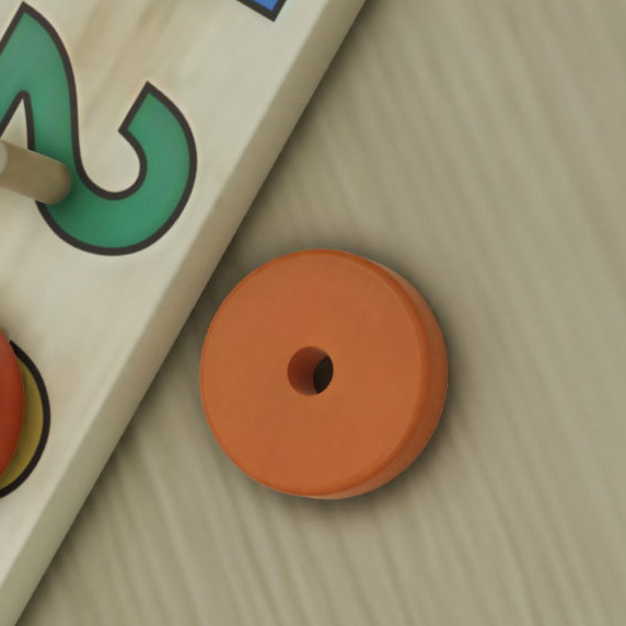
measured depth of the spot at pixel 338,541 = 0.437 m
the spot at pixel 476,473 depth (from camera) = 0.430 m
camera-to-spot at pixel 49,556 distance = 0.452 m
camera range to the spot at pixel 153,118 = 0.443 m
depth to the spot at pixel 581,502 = 0.424 m
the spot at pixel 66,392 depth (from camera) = 0.443 m
